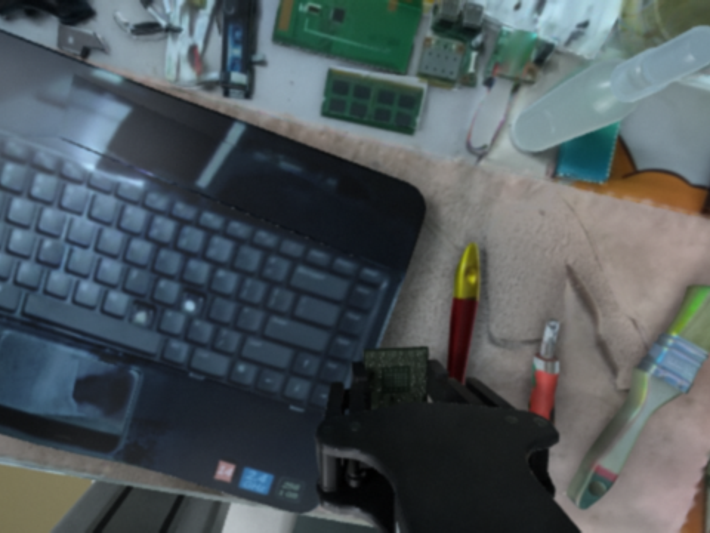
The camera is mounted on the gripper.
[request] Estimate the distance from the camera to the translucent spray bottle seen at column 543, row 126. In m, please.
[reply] About 0.216 metres
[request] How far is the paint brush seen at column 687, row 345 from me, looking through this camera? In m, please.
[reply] About 0.262 metres
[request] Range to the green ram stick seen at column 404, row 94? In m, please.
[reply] About 0.231 metres
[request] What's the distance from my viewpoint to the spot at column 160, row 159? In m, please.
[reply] About 0.199 metres
